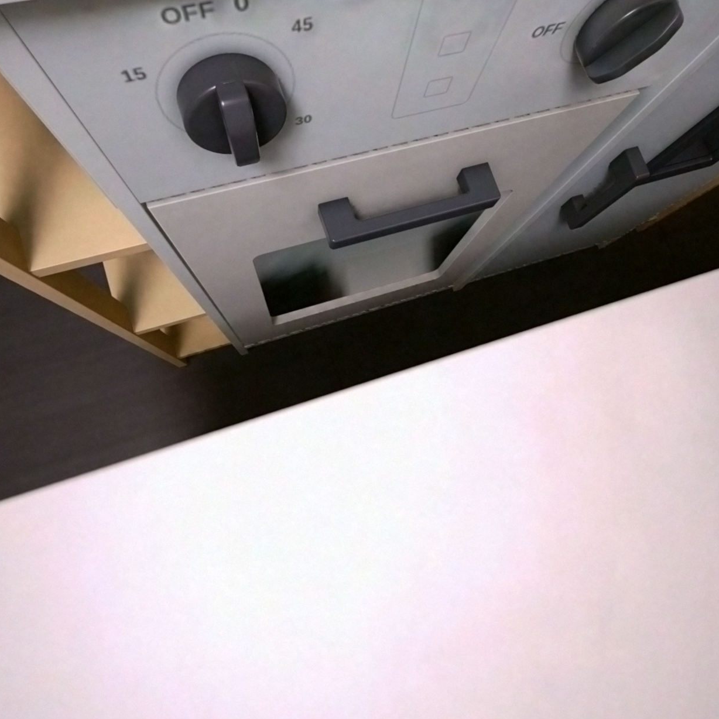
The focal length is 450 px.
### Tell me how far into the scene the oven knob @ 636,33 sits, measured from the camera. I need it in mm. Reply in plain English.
About 194mm from the camera.

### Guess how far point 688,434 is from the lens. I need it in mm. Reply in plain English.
Somewhere near 227mm.

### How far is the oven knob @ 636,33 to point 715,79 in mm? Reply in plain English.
I get 148mm.

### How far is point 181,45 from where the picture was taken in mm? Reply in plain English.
Point 181,45 sits about 148mm away.

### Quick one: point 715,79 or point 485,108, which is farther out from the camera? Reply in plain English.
Point 715,79 sits farther back.

